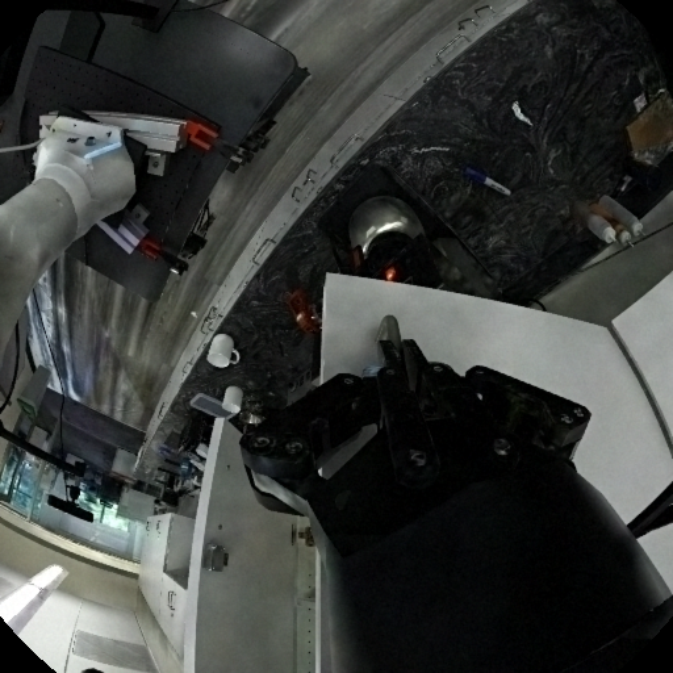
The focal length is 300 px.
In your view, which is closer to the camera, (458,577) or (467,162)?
(458,577)

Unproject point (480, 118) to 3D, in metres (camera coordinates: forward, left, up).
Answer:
(0.481, -0.311, 0.470)

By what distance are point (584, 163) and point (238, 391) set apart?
1.442 meters

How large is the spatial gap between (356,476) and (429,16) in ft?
5.418

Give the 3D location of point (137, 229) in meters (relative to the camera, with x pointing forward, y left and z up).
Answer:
(0.457, 0.375, 0.202)

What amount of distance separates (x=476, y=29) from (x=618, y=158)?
1.697 ft

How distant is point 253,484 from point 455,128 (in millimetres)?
707

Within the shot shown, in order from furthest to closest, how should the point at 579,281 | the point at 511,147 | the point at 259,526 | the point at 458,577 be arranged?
the point at 579,281 → the point at 511,147 → the point at 259,526 → the point at 458,577

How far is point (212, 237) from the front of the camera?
163.5 centimetres

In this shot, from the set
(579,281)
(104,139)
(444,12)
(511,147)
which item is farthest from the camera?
(444,12)

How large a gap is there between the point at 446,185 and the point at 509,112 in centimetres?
24.4

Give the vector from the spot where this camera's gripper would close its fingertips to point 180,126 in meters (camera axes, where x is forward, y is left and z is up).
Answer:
(0.148, 0.260, 0.314)

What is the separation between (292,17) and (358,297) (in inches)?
57.93

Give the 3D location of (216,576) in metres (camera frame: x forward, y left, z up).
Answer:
(0.319, 0.177, -0.352)

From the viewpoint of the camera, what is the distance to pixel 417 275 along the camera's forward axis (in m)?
0.320

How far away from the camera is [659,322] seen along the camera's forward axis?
0.230 metres

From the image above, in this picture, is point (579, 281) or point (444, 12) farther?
point (444, 12)

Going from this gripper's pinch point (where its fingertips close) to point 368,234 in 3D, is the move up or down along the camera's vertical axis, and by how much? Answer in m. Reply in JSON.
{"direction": "up", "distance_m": 0.216}

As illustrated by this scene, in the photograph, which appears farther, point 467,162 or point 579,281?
point 579,281

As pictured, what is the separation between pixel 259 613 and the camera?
38.1 centimetres

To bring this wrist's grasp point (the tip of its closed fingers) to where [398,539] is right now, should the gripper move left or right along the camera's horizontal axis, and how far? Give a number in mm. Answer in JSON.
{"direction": "left", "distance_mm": 24}

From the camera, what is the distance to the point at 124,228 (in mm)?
427

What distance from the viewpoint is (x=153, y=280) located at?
582 mm

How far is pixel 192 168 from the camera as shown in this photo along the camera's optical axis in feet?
1.326

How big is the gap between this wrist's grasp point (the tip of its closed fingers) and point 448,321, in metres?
0.093

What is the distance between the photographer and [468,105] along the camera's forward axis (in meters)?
0.462

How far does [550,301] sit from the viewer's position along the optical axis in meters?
0.697
